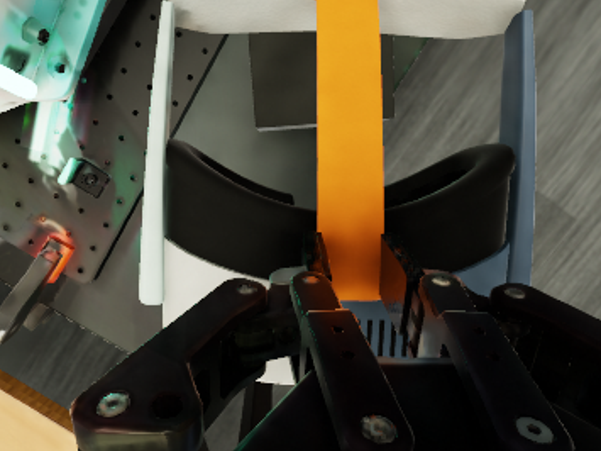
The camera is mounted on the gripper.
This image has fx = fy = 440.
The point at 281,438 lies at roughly 7.6 centimeters from the camera.
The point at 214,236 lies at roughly 17.7 centimeters from the camera.
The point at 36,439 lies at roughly 43.5 centimeters from the camera.
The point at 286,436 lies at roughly 7.6 centimeters from the camera.
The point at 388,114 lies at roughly 35.1 centimeters from the camera.
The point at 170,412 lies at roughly 8.2 centimeters from the camera.
